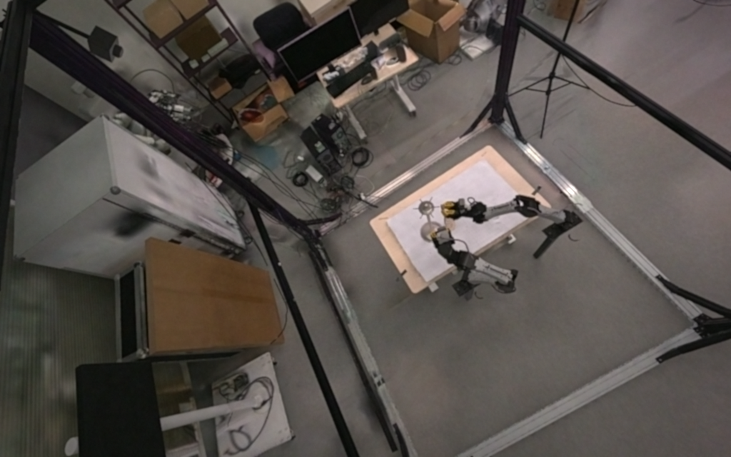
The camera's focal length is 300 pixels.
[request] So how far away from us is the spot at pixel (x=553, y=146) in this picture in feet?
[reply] I'd say 8.6 ft.
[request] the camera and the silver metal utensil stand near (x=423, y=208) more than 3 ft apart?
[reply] yes
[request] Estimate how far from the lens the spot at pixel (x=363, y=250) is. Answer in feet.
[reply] That's 9.1 ft.
